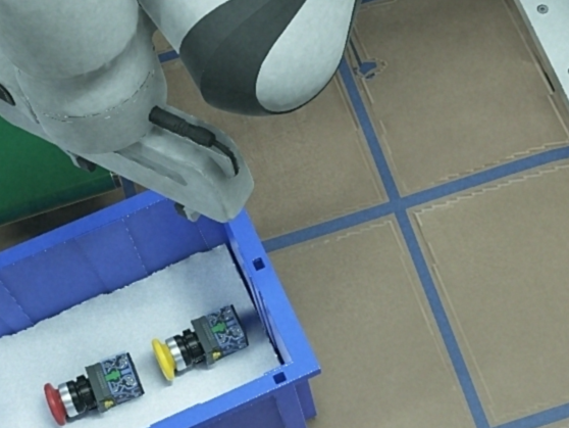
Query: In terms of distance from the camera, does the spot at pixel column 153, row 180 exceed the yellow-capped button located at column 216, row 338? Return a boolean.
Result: false
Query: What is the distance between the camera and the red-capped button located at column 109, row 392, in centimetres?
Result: about 104.1cm
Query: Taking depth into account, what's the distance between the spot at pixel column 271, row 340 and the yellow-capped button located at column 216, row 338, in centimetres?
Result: about 6.5cm
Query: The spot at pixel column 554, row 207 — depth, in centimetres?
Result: about 113.8cm
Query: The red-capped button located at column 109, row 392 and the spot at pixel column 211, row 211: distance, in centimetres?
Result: about 26.6cm
